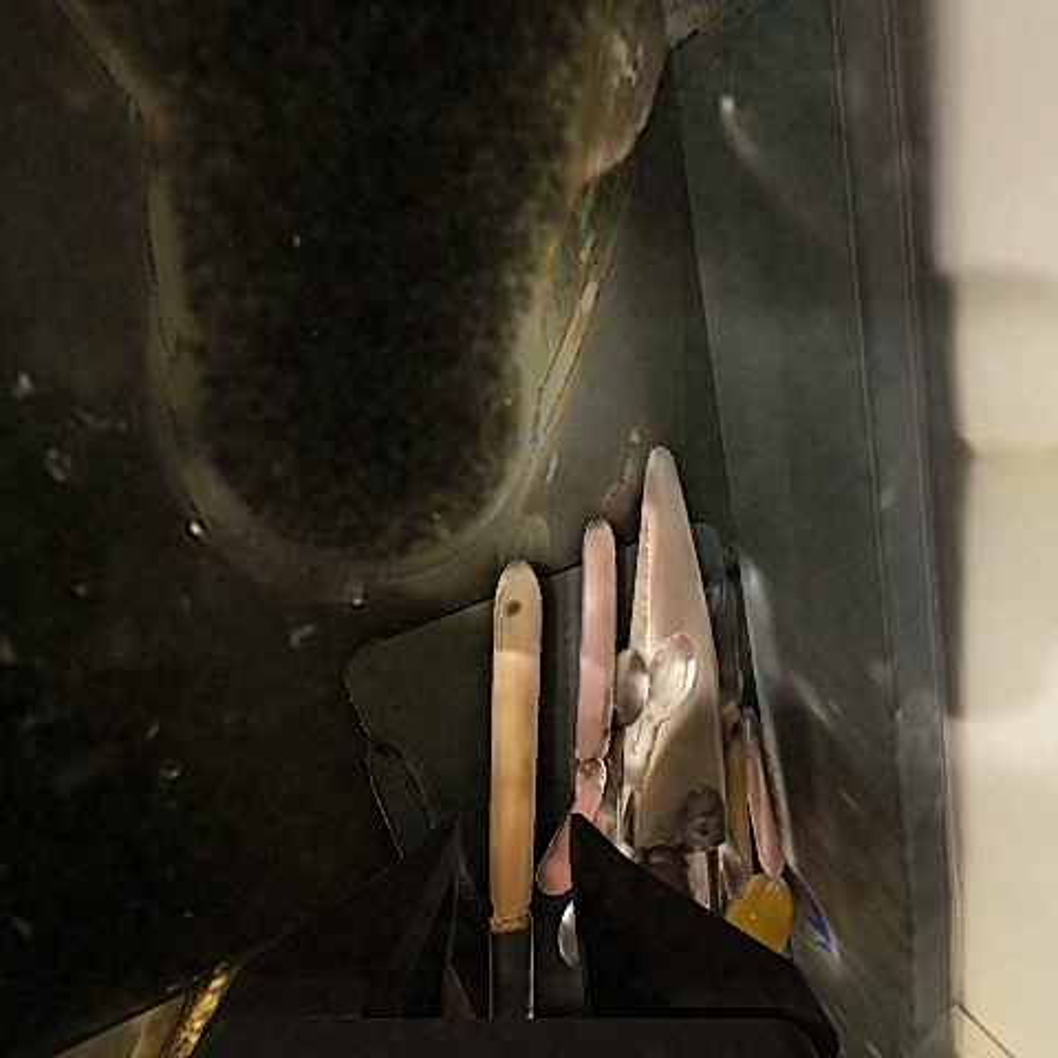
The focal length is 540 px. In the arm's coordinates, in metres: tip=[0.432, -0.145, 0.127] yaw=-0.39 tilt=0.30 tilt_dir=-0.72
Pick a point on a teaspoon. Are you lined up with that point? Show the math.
Teaspoon: at (622, 713)
Where the gripper would land: (458, 688)
Gap right in the picture ≈ 0.068 m
Gap up in the picture ≈ -0.018 m
Picture right, in the arm's axes = (cos(yaw), sin(yaw)) = (cos(-0.39), sin(-0.39)) = (0.925, -0.380)
Picture up, in the arm's axes = (-sin(yaw), cos(yaw)) = (0.380, 0.925)
Move = gap right × picture right + gap up × picture up = 0.068 × (0.925, -0.380) + (-0.018) × (0.380, 0.925) = (0.056, -0.042) m
Goal = tip + move = (0.432, -0.145) + (0.056, -0.042) = (0.488, -0.187) m
Length of the move = √(0.056² + (-0.042)²) = 0.070 m
Lined up (within 0.02 m)? 0.070 ≥ 0.02, so no
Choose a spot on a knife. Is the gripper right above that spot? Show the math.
Knife: at (679, 675)
Where the gripper would land: (458, 688)
Gap right in the picture ≈ 0.091 m
Gap up in the picture ≈ -0.001 m
Picture right, in the arm's axes = (cos(yaw), sin(yaw)) = (cos(-0.39), sin(-0.39)) = (0.925, -0.380)
Picture up, in the arm's axes = (-sin(yaw), cos(yaw)) = (0.380, 0.925)
Move = gap right × picture right + gap up × picture up = 0.091 × (0.925, -0.380) + (-0.001) × (0.380, 0.925) = (0.084, -0.036) m
Goal = tip + move = (0.432, -0.145) + (0.084, -0.036) = (0.516, -0.181) m
Length of the move = √(0.084² + (-0.036)²) = 0.091 m
Lined up (within 0.02 m)? 0.091 ≥ 0.02, so no
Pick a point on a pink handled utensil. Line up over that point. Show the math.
Pink handled utensil: at (556, 876)
Where the gripper would land: (458, 688)
Gap right in the picture ≈ 0.040 m
Gap up in the picture ≈ -0.092 m
Picture right, in the arm's axes = (cos(yaw), sin(yaw)) = (cos(-0.39), sin(-0.39)) = (0.925, -0.380)
Picture up, in the arm's axes = (-sin(yaw), cos(yaw)) = (0.380, 0.925)
Move = gap right × picture right + gap up × picture up = 0.040 × (0.925, -0.380) + (-0.092) × (0.380, 0.925) = (0.002, -0.100) m
Goal = tip + move = (0.432, -0.145) + (0.002, -0.100) = (0.434, -0.245) m
Length of the move = √(0.002² + (-0.100)²) = 0.100 m
Already lined up (within 0.02 m)? 0.100 ≥ 0.02, so no
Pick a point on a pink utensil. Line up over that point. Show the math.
Pink utensil: at (761, 816)
Where the gripper would land: (458, 688)
Gap right in the picture ≈ 0.148 m
Gap up in the picture ≈ -0.090 m
Picture right, in the arm's axes = (cos(yaw), sin(yaw)) = (cos(-0.39), sin(-0.39)) = (0.925, -0.380)
Picture up, in the arm's axes = (-sin(yaw), cos(yaw)) = (0.380, 0.925)
Move = gap right × picture right + gap up × picture up = 0.148 × (0.925, -0.380) + (-0.090) × (0.380, 0.925) = (0.103, -0.139) m
Goal = tip + move = (0.432, -0.145) + (0.103, -0.139) = (0.535, -0.284) m
Length of the move = √(0.103² + (-0.139)²) = 0.173 m
Already lined up (within 0.02 m)? 0.173 ≥ 0.02, so no
